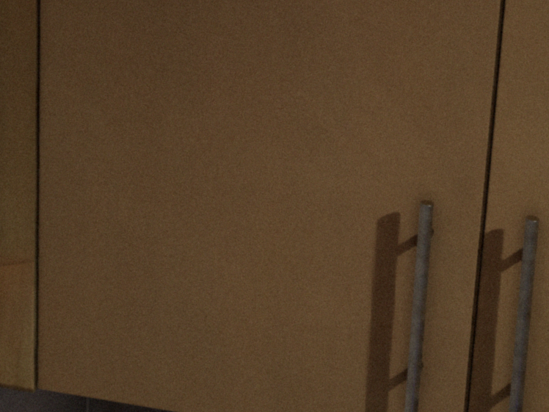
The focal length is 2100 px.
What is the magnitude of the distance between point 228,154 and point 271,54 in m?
0.10

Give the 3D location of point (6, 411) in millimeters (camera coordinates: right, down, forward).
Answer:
(-263, 201, 2057)

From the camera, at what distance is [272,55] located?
1790mm

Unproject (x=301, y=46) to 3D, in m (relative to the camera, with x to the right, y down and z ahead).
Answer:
(0.023, -0.135, 1.780)

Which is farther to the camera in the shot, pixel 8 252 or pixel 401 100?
pixel 8 252

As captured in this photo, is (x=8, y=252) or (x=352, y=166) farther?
(x=8, y=252)

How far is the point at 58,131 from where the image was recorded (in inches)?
73.58

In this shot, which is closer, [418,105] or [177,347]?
[418,105]

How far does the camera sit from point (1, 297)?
1.94m

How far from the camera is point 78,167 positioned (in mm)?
1876

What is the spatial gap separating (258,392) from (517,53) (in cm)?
40.5

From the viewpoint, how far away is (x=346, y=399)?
6.188ft

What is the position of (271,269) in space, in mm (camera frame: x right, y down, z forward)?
(-3, 57, 1861)

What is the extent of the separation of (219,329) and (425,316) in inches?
7.56

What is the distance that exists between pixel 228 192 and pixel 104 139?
12.0 centimetres

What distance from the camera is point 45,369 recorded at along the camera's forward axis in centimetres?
195.9

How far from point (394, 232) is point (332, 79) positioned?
0.15 m

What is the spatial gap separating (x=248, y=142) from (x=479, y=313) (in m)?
0.25

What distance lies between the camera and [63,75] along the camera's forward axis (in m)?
1.85

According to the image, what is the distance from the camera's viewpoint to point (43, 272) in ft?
6.31

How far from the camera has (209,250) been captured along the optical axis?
1.87m
